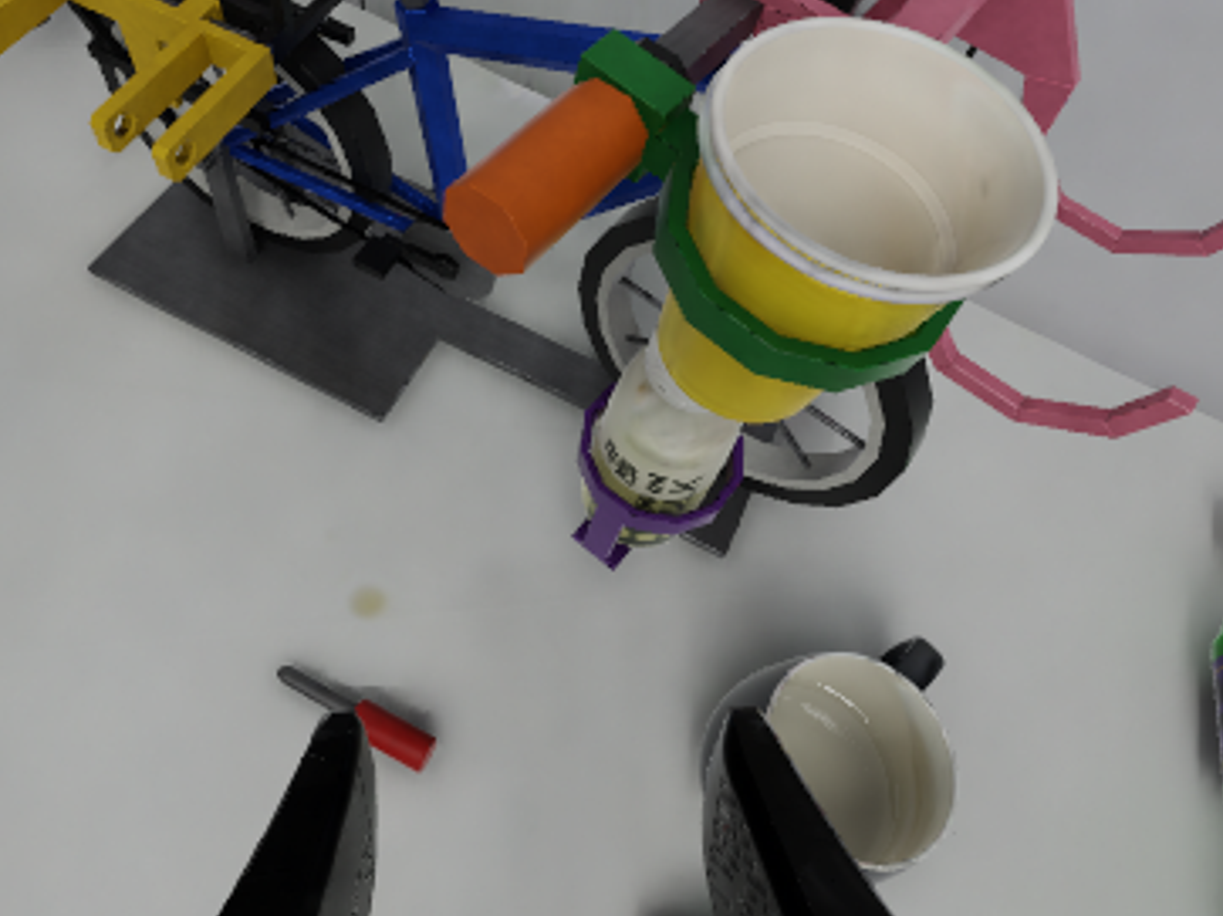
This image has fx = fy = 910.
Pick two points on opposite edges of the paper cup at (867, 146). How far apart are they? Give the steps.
Physical size ≈ 7.3 cm
Edges: (720, 72), (1047, 236)
Size in pixels = √((1047 - 720)² + (236 - 72)²) = 366 px
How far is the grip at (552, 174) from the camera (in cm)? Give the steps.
Physical size ≈ 5.3 cm
Edges: (463, 249), (634, 106)
Size in pixels = √((634 - 463)² + (249 - 106)²) = 223 px
Depth = focal length · physical size / size in pixels = 910 · 5.3 / 223 = 21.6 cm
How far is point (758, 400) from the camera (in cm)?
23.6
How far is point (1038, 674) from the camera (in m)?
0.468
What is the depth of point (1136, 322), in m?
0.544
